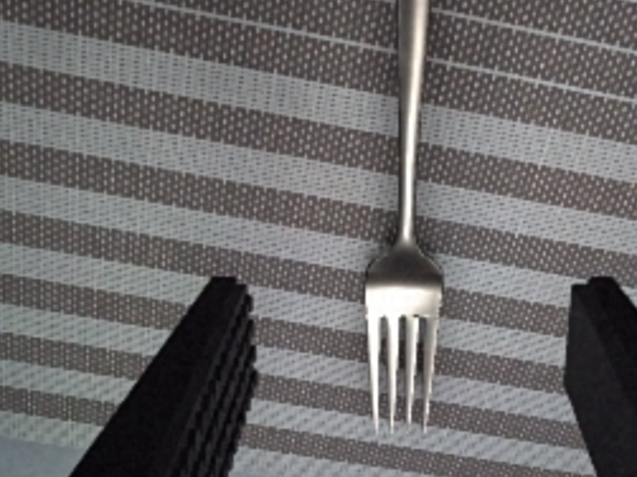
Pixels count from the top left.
How far off is the spot at pixel (420, 41) from whoever took this picture?
About 20.6 cm
How far off is the spot at pixel (417, 437) from whoever took this picture?
About 28.2 cm
How far off is the silver metal fork seen at (394, 280) from whoever took this picture?
About 24.7 cm
How far off is the spot at pixel (534, 333) from whoever took this picture?
About 25.7 cm
How far off is the spot at pixel (156, 465) from whoever took this picture?
About 9.6 cm
How far off is the spot at pixel (277, 206) from whoever took this picture?
About 24.2 cm
Where along the depth axis is the spot at pixel (204, 305), counting from the camera?
About 13.4 cm
From where this photo was taken, how far away is the spot at pixel (85, 115)?
About 23.3 cm
